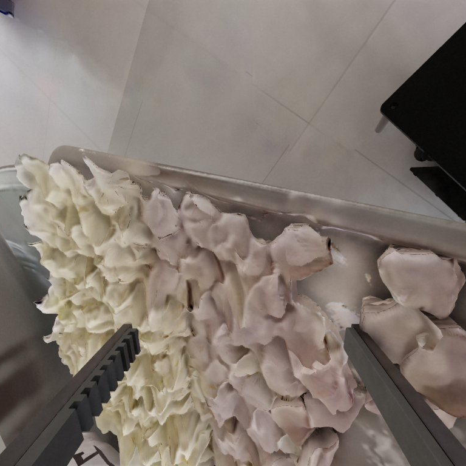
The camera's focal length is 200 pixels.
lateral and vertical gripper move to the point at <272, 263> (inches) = 1 to the right, 1 up
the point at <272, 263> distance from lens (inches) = 4
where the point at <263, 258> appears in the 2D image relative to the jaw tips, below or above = above
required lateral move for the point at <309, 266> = right
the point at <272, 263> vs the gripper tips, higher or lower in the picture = higher
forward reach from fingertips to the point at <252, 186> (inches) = 1
